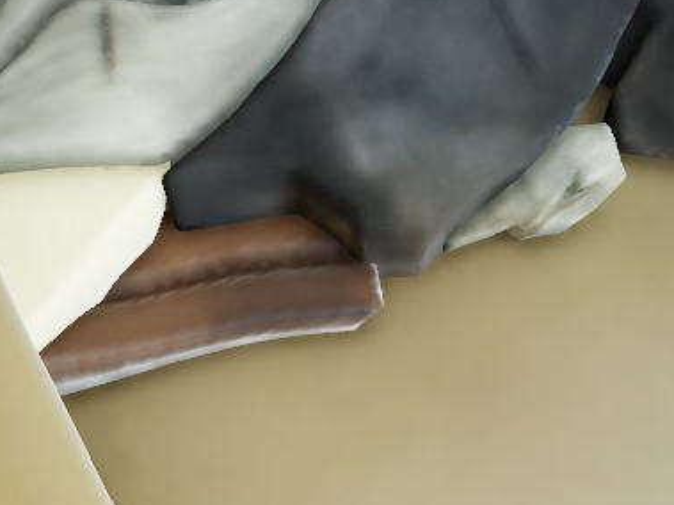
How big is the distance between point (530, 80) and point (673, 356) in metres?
0.165

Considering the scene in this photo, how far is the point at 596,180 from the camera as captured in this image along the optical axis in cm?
62.0

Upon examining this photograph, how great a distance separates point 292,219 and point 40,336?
6.07 inches

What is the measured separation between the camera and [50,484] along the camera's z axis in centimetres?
30.2

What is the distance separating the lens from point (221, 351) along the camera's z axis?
0.571 m

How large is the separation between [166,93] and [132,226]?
2.55 inches

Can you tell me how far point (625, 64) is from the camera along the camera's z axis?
723 mm

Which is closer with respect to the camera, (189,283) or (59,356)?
(59,356)

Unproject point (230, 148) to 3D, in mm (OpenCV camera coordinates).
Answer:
(-50, -49, 537)

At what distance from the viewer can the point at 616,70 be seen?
730mm

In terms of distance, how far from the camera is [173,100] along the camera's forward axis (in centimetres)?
53.4

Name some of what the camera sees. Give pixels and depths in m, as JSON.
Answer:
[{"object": "dark cloth", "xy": [424, 132], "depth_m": 0.570}]

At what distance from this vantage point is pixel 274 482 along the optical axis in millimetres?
539

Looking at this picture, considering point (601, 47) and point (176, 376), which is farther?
point (601, 47)

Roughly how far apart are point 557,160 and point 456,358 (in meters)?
0.128

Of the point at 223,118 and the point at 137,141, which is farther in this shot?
the point at 223,118

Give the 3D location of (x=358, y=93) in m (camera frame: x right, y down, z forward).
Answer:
(0.010, -0.078, 0.561)

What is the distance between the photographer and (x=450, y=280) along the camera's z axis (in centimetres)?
61.0
